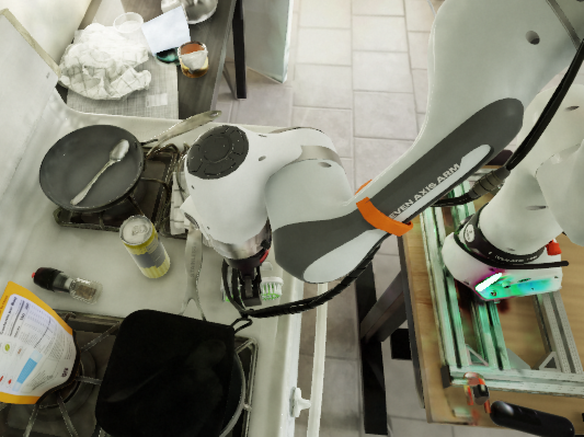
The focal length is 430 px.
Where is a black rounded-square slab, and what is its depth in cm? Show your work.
Pixel: (174, 370)
Endpoints: (105, 370), (231, 381)
Span in pixels = √((231 - 105)² + (381 - 370)²) = 126 px
Actual span ≈ 17.6 cm
Distance from the camera = focal length × actual span / span in pixels = 430 × 17.6 / 126 = 60.1 cm
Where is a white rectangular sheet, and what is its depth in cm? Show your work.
Pixel: (161, 39)
Endpoints: (146, 40), (187, 22)
Span in pixels = √((187 - 146)² + (40 - 22)²) = 45 px
Actual span ≈ 14.2 cm
Distance from the camera = focal length × actual span / span in pixels = 430 × 14.2 / 45 = 135.7 cm
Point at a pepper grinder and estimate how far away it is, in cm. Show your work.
Pixel: (48, 283)
Endpoints: (33, 273), (100, 295)
Span in pixels = √((100 - 33)² + (295 - 273)²) = 71 px
Actual span ≈ 12.7 cm
Distance from the camera = focal length × actual span / span in pixels = 430 × 12.7 / 71 = 76.9 cm
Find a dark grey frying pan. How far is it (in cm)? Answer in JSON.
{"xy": [71, 168], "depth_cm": 88.1}
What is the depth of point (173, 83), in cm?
126.9
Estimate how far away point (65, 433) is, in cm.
69.6
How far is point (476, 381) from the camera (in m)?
0.802
